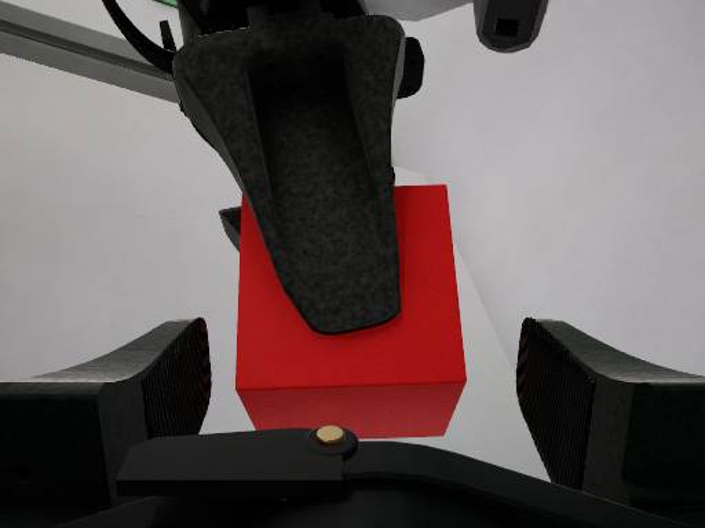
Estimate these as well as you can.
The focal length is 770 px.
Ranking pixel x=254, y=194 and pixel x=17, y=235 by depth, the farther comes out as pixel x=17, y=235.
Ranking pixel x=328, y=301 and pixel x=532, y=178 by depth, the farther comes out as pixel x=532, y=178.
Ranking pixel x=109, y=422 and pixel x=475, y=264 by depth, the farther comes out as pixel x=475, y=264.
